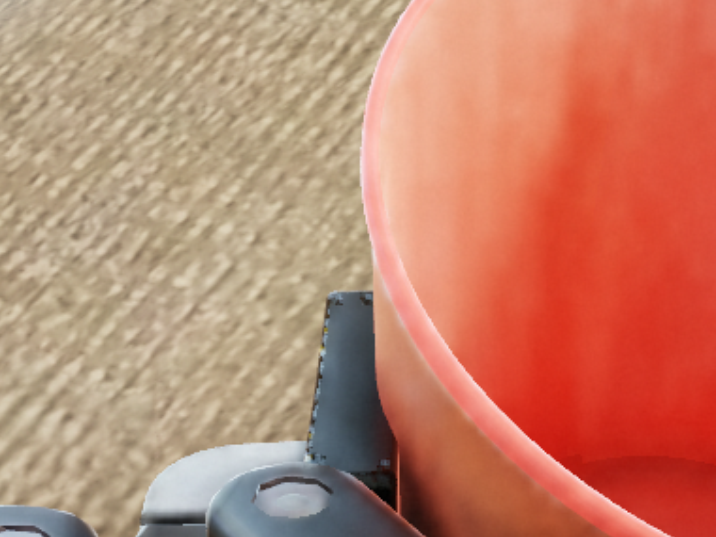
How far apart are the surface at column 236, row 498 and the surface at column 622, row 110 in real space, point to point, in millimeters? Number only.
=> 67
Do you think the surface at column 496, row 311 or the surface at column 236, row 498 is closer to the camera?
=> surface at column 236, row 498
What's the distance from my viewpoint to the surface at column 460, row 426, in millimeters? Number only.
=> 114
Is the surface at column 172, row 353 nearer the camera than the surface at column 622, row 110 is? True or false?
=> false
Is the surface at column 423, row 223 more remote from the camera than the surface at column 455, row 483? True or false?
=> true
